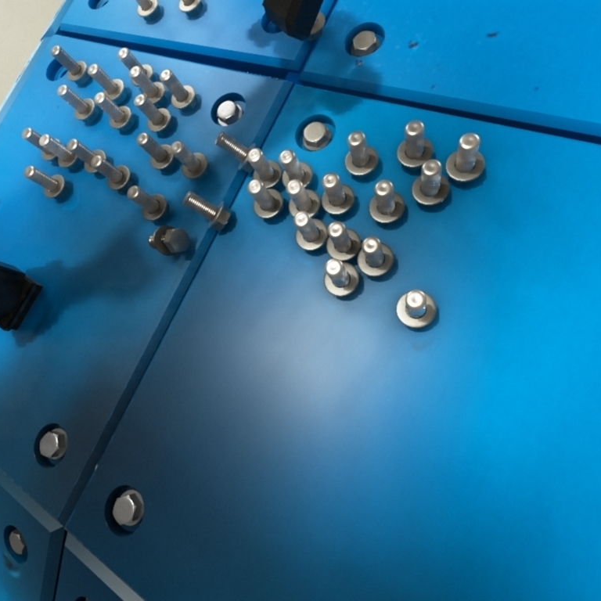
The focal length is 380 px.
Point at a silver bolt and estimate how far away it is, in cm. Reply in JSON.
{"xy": [418, 127], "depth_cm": 32.7}
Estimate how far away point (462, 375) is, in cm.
31.5
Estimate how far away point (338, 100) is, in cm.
41.4
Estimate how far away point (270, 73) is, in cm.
47.4
